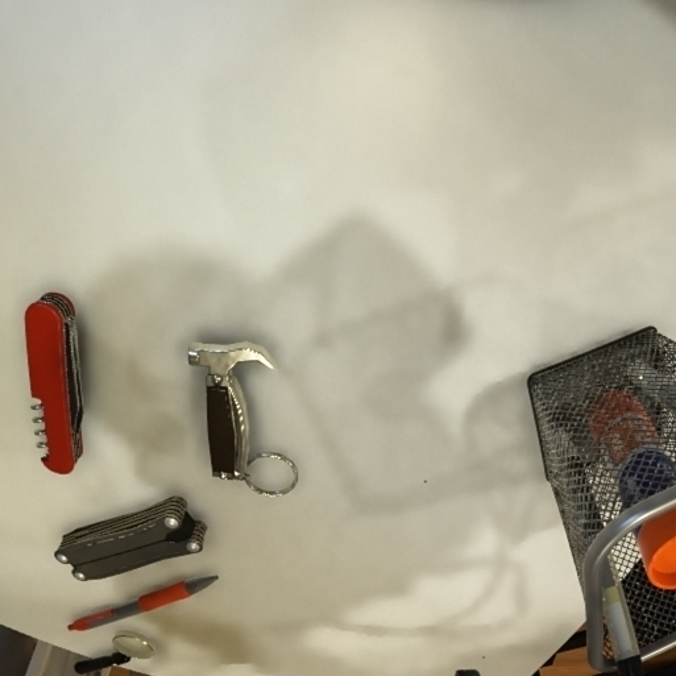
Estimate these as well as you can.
Operator: depth check: the silver multitool at (123, 534) vs the metal mesh basket at (596, 551), which is farther
Robot: The silver multitool
Operator: How far away from the viewer does the red pocket knife at (41, 319) sit?
Robot: 18.8 centimeters
Operator: Depth estimate for the red gray pen at (90, 619), please.
Robot: 28.1 centimeters
Operator: What's the 3D distance the red pocket knife at (41, 319) to the red gray pen at (90, 619)?
Robot: 22.0 centimeters
